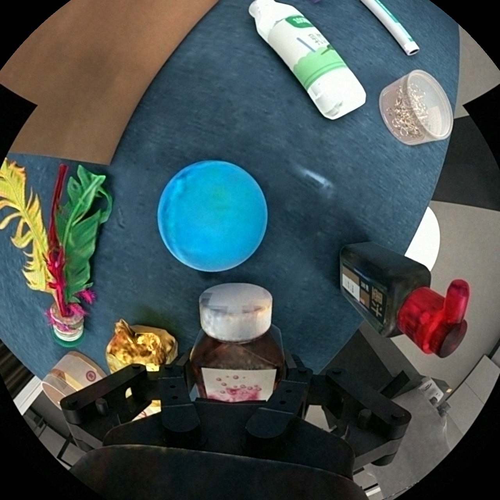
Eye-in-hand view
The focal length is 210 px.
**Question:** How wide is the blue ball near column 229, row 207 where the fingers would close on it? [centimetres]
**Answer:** 5.7

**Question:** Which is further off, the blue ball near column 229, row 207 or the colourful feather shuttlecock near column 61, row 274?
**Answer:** colourful feather shuttlecock

